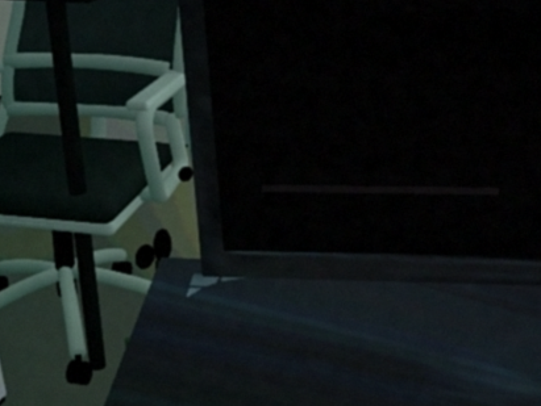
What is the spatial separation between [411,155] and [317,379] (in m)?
0.19

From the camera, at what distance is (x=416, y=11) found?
634 mm

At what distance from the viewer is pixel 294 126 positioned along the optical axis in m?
0.66

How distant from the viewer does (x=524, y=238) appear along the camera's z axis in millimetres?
648

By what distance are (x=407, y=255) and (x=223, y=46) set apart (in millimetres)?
206

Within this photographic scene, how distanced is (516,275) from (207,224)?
0.24 m

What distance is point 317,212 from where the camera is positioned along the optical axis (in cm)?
66.4

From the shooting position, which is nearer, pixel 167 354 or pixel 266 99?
pixel 167 354

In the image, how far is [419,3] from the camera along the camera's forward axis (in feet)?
2.08

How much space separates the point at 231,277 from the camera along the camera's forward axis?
0.68 meters

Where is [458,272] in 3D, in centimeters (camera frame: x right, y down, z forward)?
(14.2, 5.2, 65.8)

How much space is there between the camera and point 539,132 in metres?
0.64

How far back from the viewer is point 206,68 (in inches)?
25.74

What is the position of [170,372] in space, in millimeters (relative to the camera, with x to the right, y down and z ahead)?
(-66, 112, 574)

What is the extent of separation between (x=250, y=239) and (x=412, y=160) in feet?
0.44

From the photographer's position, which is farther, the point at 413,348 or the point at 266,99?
the point at 266,99

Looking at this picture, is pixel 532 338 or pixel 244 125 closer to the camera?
pixel 532 338

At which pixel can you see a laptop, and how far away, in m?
[379, 258], 0.664 m
